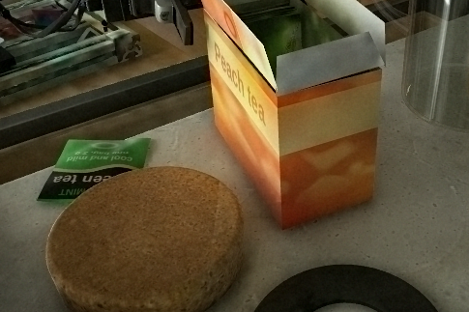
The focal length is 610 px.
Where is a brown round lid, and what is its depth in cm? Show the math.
Pixel: (146, 261)
Edge pixels: (55, 284), (243, 214)
Apparent size = sqrt((243 - 55)^2 + (284 - 214)^2) = 201 px
True size: about 11.2 cm
Distance from the camera = focal length * true size / apparent size = 610 * 11.2 / 201 = 34.0 cm
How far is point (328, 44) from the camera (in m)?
0.356
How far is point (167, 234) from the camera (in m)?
0.366
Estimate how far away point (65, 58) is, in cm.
87.1
